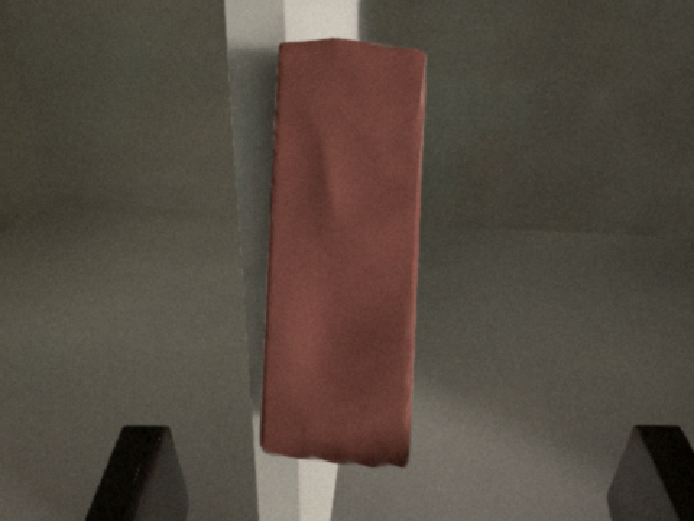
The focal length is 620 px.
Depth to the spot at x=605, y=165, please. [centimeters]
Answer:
~55.2 cm
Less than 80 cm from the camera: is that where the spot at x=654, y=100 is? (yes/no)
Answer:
Yes
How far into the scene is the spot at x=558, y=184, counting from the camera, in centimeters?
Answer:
~56.3 cm
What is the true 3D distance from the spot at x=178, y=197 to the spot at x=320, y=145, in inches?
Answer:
~20.6 in
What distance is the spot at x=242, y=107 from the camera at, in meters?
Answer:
~0.127 m
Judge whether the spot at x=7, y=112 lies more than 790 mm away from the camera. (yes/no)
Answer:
No
